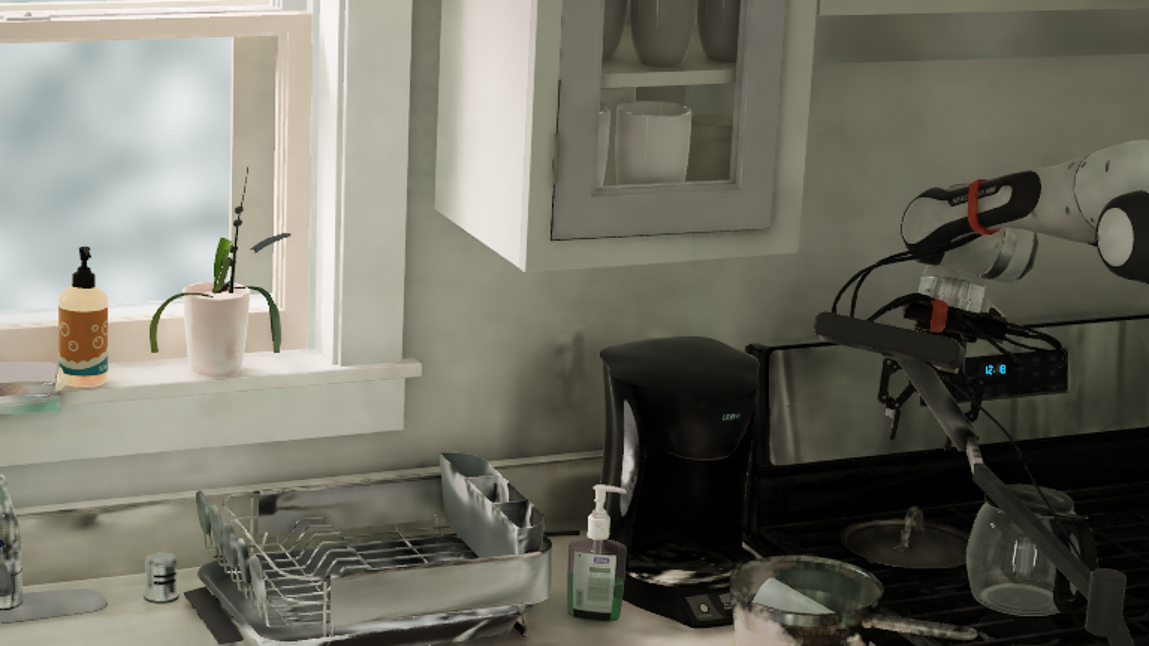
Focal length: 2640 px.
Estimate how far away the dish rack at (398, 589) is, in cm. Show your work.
Actual size ≈ 42.1 cm
Opposite edges: (217, 560), (552, 560)
Size in the image = 552 − 217 = 335 px
Depth = focal length × actual size / size in the image = 2640 × 42.1 / 335 = 331.8 cm
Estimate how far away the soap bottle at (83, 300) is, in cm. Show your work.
Actual size ≈ 18.1 cm
Opposite edges: (83, 247), (83, 387)
Size in the image = 387 − 247 = 140 px
Depth = focal length × actual size / size in the image = 2640 × 18.1 / 140 = 341.3 cm
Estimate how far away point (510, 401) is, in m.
3.656
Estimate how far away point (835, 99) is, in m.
3.727
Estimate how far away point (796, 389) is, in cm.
366.8
